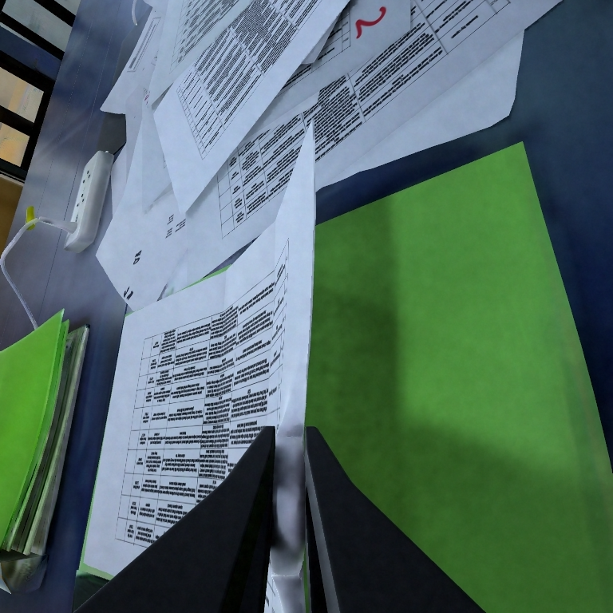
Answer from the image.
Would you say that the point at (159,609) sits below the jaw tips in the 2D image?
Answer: yes
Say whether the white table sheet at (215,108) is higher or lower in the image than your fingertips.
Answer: higher
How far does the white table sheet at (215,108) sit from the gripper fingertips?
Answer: 36.3 centimetres
